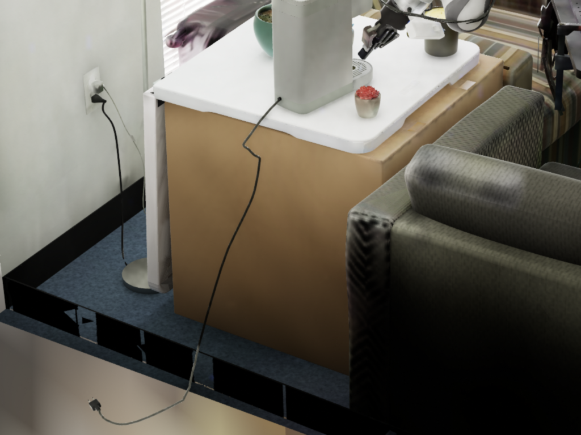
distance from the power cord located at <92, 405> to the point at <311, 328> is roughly 0.62 m
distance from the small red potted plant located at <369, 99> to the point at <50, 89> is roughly 0.96 m
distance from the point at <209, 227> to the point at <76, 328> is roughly 0.46 m
